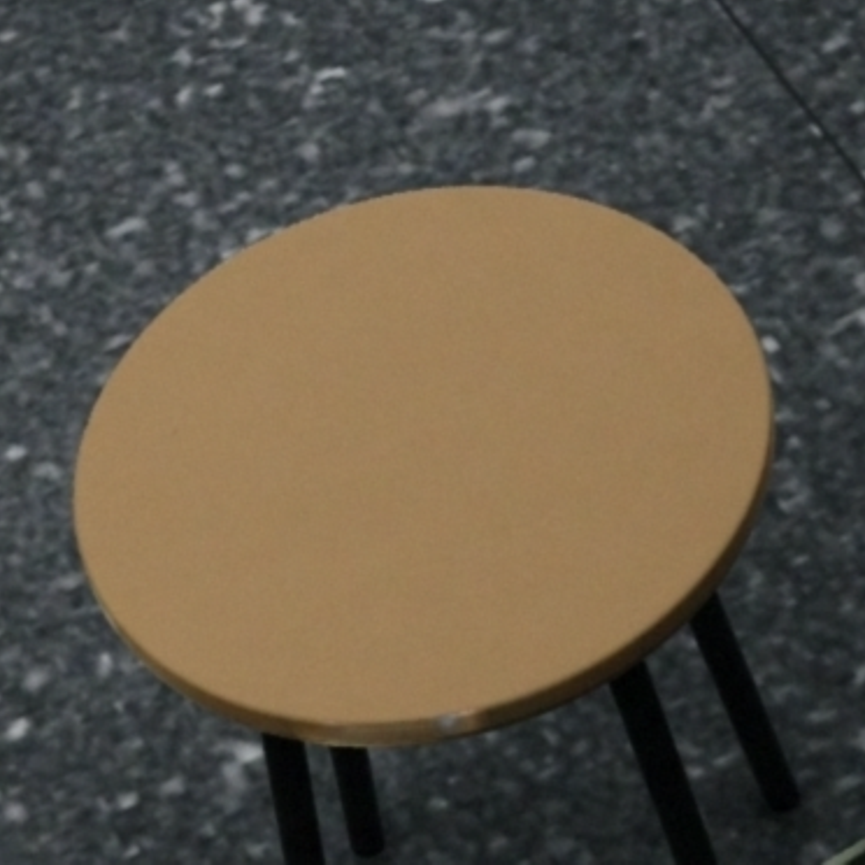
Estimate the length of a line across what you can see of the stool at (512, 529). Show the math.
Actual span: about 31.4 cm
Opposite edges: (81, 558), (757, 514)
Apparent span = sqrt((757 - 81)^2 + (558 - 514)^2) = 677 px
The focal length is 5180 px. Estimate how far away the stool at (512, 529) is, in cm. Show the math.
Distance from the camera = focal length * actual span / apparent span = 5180 * 31.4 / 677 = 240.3 cm
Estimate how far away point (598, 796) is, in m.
2.805
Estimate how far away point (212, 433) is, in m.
2.438
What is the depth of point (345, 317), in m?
2.469
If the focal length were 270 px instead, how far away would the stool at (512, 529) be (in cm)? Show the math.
Distance from the camera = focal length * actual span / apparent span = 270 * 31.4 / 677 = 12.5 cm
